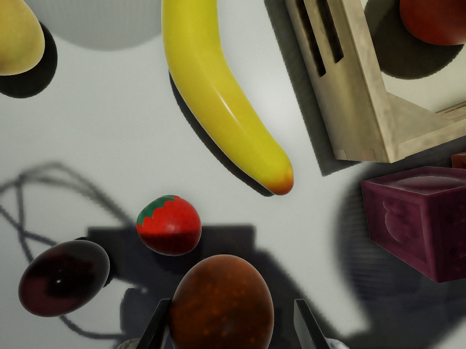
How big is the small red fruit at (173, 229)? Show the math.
Actual size ≈ 4.4 cm
Edges: (148, 204), (193, 249)
Size in the image = √((193 − 148)² + (249 − 204)²) = 64 px
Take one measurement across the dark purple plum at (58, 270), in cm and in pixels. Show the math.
Actual size ≈ 4.8 cm
Edges: (45, 250), (82, 306)
Size in the image = √((82 − 45)² + (306 − 250)²) = 67 px
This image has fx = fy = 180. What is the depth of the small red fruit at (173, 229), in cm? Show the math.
Depth = focal length × actual size ÷ size in the image = 180 × 4.4 ÷ 64 = 12.4 cm
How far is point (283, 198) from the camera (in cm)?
15.4
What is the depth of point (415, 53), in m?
0.13
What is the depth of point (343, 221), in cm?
15.5
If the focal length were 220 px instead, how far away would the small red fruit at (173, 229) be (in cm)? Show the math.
Depth = focal length × actual size ÷ size in the image = 220 × 4.4 ÷ 64 = 15.1 cm
